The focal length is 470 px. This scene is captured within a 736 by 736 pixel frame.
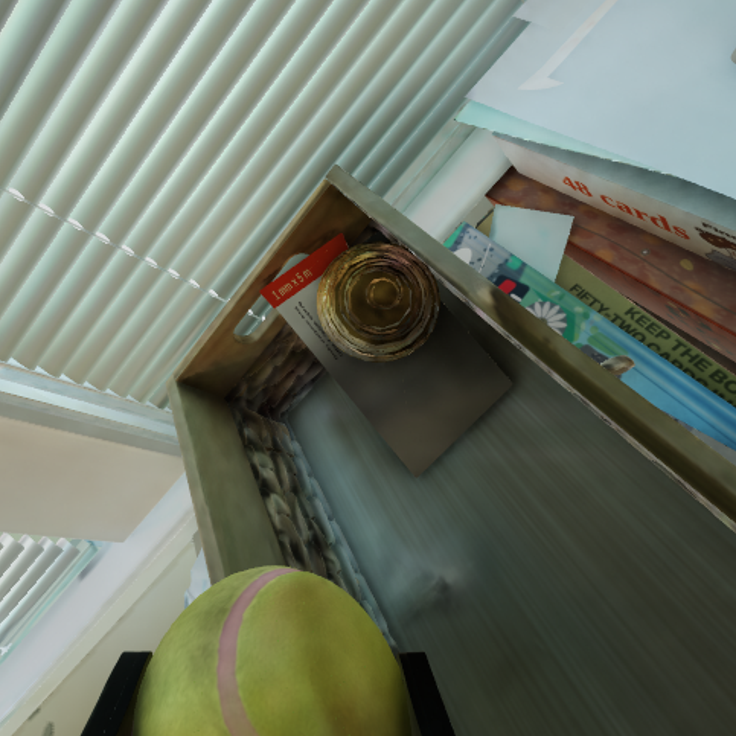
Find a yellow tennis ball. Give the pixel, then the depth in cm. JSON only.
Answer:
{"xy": [275, 669], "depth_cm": 10.0}

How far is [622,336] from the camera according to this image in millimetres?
280

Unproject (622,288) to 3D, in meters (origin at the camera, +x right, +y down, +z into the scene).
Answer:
(0.161, -0.057, 0.329)

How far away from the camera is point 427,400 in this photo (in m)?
0.302

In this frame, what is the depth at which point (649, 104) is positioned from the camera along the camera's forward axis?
0.240 metres

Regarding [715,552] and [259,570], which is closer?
[259,570]

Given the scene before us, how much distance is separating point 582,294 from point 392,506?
17.5 centimetres

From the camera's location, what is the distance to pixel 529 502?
0.911 ft

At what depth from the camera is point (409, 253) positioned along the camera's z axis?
27.2cm

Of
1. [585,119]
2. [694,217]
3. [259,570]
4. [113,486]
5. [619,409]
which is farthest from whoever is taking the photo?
[113,486]

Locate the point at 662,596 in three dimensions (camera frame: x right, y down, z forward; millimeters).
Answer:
(119, 90, 239)

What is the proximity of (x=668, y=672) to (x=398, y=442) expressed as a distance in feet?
0.479

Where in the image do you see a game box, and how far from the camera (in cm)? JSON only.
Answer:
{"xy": [684, 360], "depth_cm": 26.5}

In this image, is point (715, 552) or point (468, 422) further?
point (468, 422)

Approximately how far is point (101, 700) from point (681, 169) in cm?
27.8

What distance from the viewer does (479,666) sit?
0.890 feet

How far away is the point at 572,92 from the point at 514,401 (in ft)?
0.599

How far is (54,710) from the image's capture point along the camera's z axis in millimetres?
670

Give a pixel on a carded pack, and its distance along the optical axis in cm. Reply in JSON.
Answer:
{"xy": [412, 358], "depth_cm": 29.6}

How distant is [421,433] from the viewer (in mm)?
308
